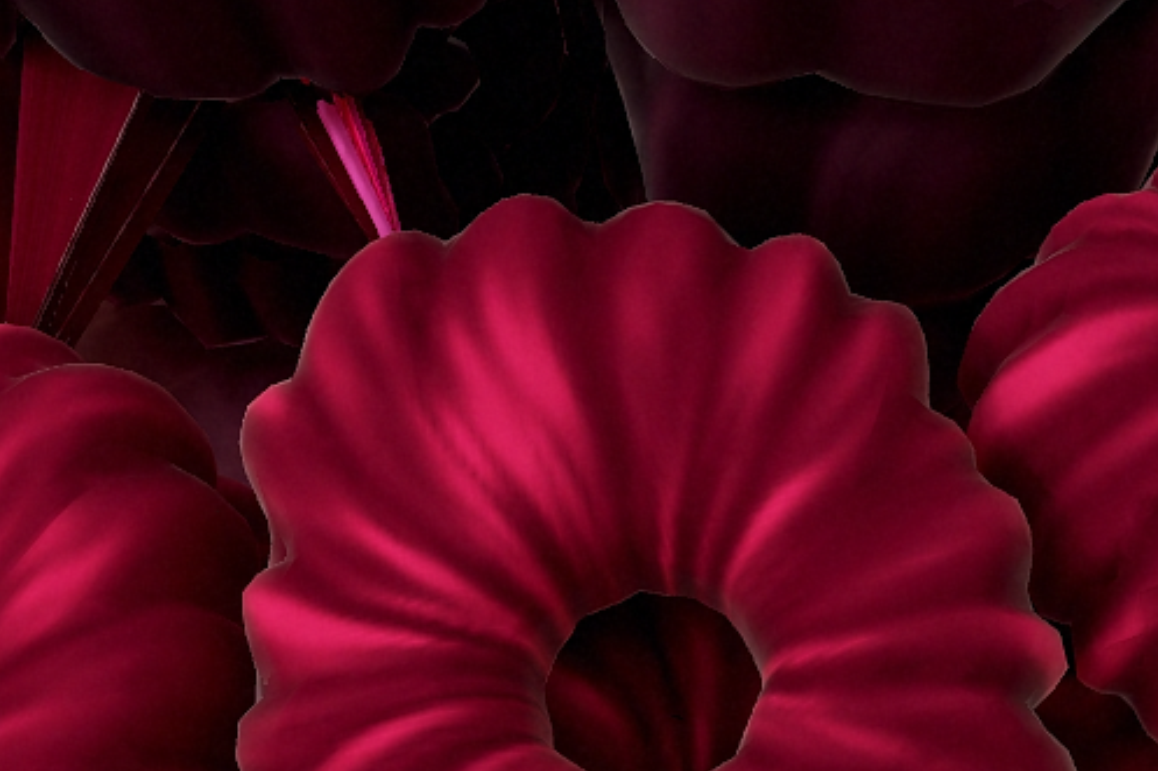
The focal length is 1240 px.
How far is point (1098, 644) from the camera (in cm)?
12.0
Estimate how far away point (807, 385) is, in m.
0.119
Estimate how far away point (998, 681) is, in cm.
11.0
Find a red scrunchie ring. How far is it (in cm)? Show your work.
Location: (534, 343)
Endpoints: (267, 525), (1029, 525)
Size in pixels = 1029 − 267 = 762 px
True size ≈ 7.2 cm
Depth = focal length × true size / size in pixels = 1240 × 7.2 / 762 = 11.7 cm
